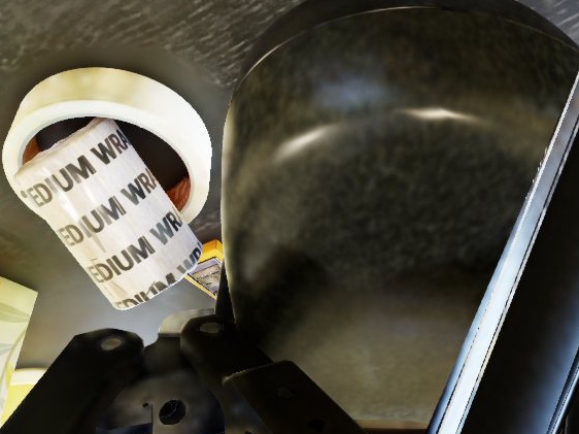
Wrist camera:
Prompt: is the bandage roll at [77, 195] thinner than 7 cm across
Response: Yes

Prompt: From the bandage roll at [77, 195], how far is the tape roll at [108, 90]?
Response: Approximately 4.6 cm

Prompt: Estimate the actual length of the bandage roll at [77, 195].
Response: Approximately 7.8 cm

Prompt: Report the depth value at the tape roll at [108, 90].
Response: Approximately 25.6 cm

